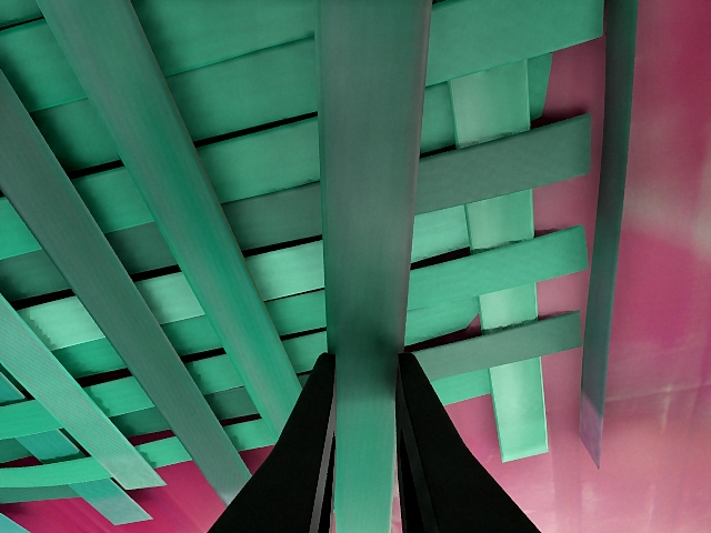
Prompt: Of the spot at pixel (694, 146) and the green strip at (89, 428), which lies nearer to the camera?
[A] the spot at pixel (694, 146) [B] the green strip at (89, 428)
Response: [A]

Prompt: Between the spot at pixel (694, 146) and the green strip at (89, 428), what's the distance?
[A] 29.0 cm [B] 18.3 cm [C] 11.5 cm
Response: [B]

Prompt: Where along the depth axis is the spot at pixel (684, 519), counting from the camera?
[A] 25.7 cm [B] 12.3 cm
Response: [A]

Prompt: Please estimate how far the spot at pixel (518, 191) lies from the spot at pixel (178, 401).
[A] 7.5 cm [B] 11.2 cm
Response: [B]

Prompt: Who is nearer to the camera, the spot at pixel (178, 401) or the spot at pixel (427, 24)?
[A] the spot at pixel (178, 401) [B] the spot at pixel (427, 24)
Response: [B]

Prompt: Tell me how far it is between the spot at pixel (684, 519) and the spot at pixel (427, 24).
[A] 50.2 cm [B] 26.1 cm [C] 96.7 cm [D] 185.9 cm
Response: [B]

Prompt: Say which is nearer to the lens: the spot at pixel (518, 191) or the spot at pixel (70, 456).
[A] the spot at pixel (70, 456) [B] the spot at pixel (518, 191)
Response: [B]

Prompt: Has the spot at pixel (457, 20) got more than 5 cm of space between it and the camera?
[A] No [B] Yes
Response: [B]

